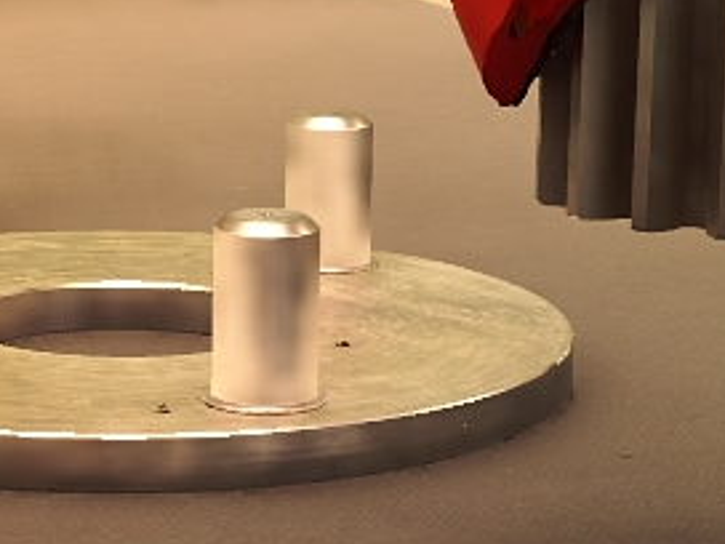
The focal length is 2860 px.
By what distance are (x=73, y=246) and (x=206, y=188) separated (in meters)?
0.10

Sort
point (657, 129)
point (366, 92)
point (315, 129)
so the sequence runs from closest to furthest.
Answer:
1. point (657, 129)
2. point (315, 129)
3. point (366, 92)

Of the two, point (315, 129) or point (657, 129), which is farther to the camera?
point (315, 129)

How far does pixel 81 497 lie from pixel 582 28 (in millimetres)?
119

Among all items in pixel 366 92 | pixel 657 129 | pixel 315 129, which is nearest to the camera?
pixel 657 129

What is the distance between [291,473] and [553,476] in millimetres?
36

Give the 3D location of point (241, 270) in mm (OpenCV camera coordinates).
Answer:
(-16, 0, 380)

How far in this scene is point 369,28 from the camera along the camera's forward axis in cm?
86.3

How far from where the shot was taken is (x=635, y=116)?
0.28m

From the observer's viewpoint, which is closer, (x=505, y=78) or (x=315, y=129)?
(x=505, y=78)

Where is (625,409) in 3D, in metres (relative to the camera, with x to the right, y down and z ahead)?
(0.039, 0.020, 0.422)

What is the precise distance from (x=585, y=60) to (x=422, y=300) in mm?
175

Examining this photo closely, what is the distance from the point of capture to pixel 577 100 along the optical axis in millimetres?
283

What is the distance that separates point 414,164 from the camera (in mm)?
628

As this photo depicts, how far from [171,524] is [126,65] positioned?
16.57 inches

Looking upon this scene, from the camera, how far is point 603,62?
0.28 meters

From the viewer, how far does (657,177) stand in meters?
0.28

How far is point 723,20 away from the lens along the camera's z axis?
0.897 ft

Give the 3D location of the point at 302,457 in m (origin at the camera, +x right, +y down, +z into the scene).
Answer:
(-0.008, 0.024, 0.378)

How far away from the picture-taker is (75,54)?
2.588 ft

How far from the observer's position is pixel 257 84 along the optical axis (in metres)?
0.74

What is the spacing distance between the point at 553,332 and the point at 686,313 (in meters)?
0.06
